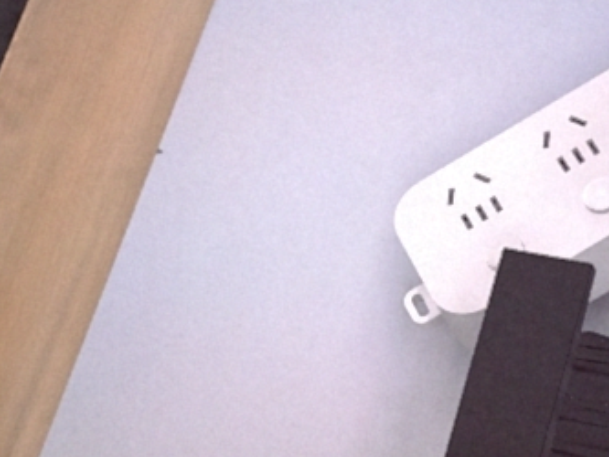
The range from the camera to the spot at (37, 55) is 105 cm.
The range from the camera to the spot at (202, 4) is 103 cm.
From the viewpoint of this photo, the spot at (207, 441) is 94 cm away.
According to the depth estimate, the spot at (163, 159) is 99 cm from the camera.
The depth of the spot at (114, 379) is 96 cm.
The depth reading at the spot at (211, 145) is 99 cm.
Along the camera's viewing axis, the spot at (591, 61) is 95 cm out.
